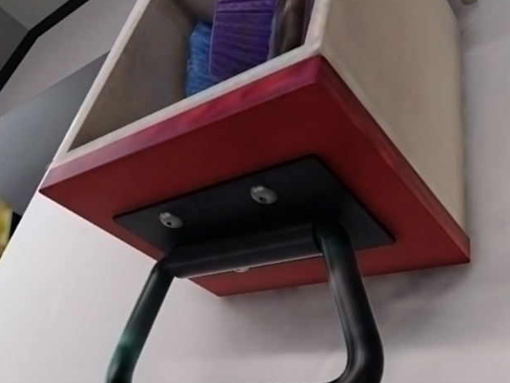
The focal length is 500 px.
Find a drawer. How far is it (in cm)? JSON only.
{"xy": [379, 198], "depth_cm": 13.8}
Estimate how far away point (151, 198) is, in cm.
15.8
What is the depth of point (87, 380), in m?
0.249
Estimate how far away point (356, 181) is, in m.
0.134
